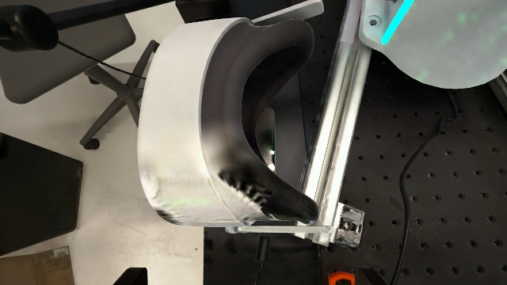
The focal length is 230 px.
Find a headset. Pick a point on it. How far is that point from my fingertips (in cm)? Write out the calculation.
Where the fingertips would meet: pixel (249, 268), depth ≈ 10.5 cm
Headset: pixel (183, 143), depth ≈ 14.4 cm
Ahead = object depth − fingertip depth = 14.4 − 10.5 = 3.9 cm
Right of the fingertips ≈ -4.3 cm
Down from the fingertips ≈ -5.8 cm
Total distance = √(ahead² + right² + down²) = √(3.9² + (-4.3)² + (-5.8)²) = 8.2 cm
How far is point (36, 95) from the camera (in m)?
0.686
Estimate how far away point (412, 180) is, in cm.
26.8
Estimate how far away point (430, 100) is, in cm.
28.8
